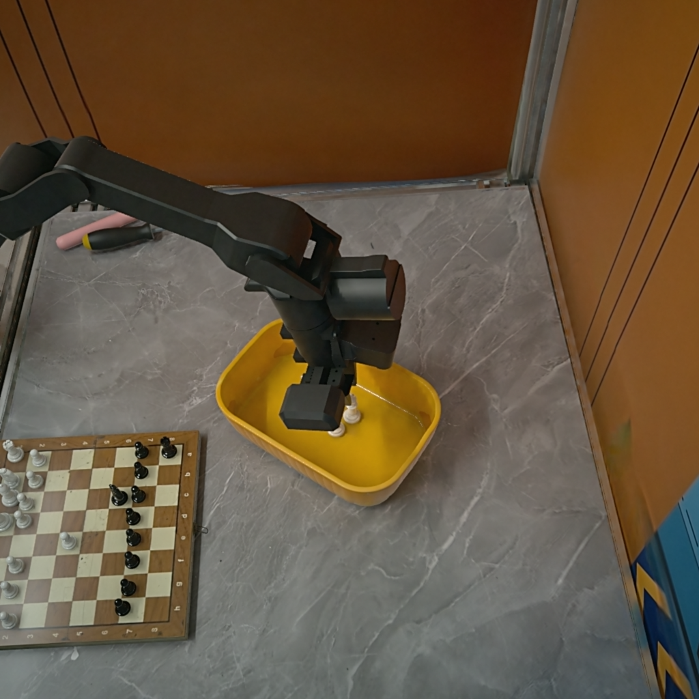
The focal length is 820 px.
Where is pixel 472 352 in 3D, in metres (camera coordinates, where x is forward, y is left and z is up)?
(1.045, -0.156, -0.004)

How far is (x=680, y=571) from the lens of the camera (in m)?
0.77

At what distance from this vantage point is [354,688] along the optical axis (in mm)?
816

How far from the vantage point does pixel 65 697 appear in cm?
81.6

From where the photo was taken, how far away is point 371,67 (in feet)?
3.52

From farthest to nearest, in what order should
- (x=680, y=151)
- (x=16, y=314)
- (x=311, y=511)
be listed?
(x=16, y=314), (x=311, y=511), (x=680, y=151)

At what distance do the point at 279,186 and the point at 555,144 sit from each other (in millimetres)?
419

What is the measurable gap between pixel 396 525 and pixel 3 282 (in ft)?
2.11

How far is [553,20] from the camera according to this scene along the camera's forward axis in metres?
1.01

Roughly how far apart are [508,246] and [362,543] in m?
0.48

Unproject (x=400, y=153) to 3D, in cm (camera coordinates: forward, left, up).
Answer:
(121.3, -7.5, 28.9)

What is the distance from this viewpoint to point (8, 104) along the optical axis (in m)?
1.13

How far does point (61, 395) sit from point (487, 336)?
542mm

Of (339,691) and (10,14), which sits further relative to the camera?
(10,14)

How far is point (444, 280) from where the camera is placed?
3.655ft

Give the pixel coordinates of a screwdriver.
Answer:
[95, 239]

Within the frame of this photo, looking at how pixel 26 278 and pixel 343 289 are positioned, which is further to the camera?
pixel 26 278

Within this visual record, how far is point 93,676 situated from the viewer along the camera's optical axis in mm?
828
